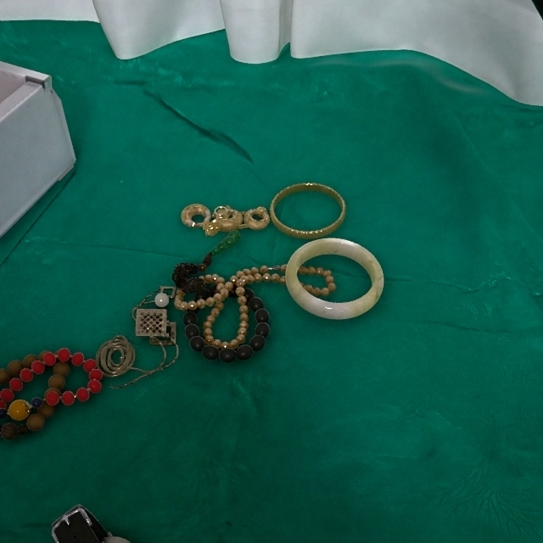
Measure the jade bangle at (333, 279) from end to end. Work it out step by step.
Actual size ≈ 7.8 cm
Opposite edges: (286, 279), (383, 279)
Size in the image = 383 - 286 = 97 px
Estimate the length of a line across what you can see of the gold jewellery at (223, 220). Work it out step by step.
Actual size ≈ 7.8 cm
Opposite edges: (181, 219), (268, 223)
Size in the image = √((268 - 181)² + (223 - 219)²) = 87 px
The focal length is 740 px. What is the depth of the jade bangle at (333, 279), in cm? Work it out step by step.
Distance = focal length · actual size / size in the image = 740 · 7.8 / 97 = 59.5 cm
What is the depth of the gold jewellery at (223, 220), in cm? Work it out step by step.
Distance = focal length · actual size / size in the image = 740 · 7.8 / 87 = 66.3 cm
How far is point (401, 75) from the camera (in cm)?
77.6
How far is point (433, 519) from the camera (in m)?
0.474
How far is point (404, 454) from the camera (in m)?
0.505
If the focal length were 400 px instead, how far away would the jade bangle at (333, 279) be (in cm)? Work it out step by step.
Distance = focal length · actual size / size in the image = 400 · 7.8 / 97 = 32.2 cm
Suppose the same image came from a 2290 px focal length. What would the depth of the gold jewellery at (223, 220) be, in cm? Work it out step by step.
Distance = focal length · actual size / size in the image = 2290 · 7.8 / 87 = 205.3 cm
